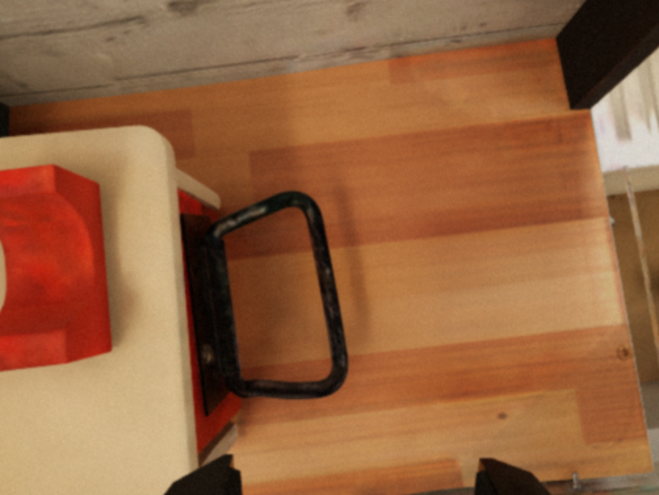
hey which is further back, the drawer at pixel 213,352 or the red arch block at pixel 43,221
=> The drawer.
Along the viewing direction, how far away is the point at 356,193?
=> 28.4 centimetres.
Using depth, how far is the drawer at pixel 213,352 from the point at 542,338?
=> 17.8 centimetres.
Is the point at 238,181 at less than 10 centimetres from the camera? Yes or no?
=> No.
